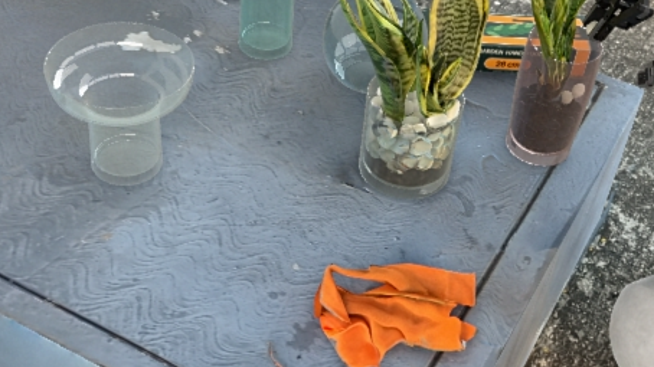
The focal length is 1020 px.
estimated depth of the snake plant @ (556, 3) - 4.5 feet
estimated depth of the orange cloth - 4.2 feet
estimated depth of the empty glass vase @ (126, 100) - 4.6 feet
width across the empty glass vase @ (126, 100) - 0.6 feet
